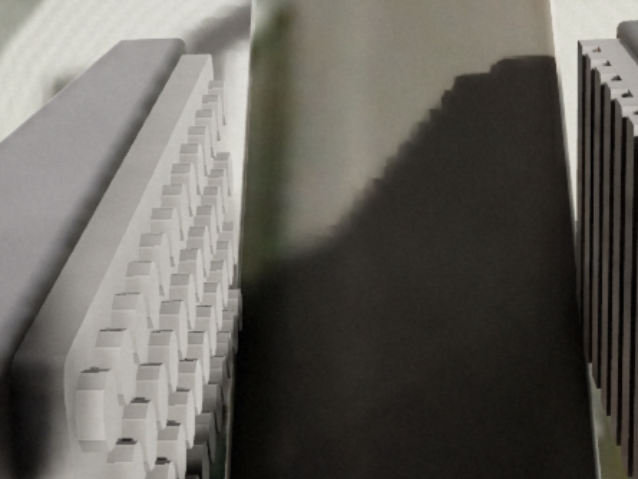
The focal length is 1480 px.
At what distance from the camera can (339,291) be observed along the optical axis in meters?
0.11

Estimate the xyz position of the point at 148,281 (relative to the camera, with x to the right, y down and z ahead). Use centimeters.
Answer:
(-0.8, 0.2, 6.7)

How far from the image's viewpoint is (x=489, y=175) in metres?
0.12

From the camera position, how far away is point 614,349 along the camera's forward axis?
0.298ft

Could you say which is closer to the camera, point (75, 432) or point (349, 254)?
point (75, 432)

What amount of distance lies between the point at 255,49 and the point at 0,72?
0.456 ft

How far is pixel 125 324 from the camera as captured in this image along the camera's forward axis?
63 millimetres

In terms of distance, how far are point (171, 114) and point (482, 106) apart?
0.04m

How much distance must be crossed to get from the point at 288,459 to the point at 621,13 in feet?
0.50

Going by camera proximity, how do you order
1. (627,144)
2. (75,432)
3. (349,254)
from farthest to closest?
(349,254)
(627,144)
(75,432)

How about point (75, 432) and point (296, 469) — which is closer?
point (75, 432)

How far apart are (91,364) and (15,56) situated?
0.20 metres

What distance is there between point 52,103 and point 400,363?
0.108 feet

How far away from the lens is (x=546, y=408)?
0.339 feet

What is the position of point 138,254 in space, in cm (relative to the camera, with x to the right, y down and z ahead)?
(-0.9, 0.1, 7.1)

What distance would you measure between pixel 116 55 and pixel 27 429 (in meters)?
0.05

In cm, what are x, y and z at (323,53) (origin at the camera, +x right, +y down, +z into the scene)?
(0.0, -1.6, 12.4)

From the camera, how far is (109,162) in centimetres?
7.6

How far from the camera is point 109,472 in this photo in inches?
2.41

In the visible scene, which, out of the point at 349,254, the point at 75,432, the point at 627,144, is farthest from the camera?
the point at 349,254

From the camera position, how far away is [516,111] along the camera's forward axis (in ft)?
0.39

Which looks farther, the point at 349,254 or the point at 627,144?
the point at 349,254

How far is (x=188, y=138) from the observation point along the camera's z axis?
9.0 centimetres
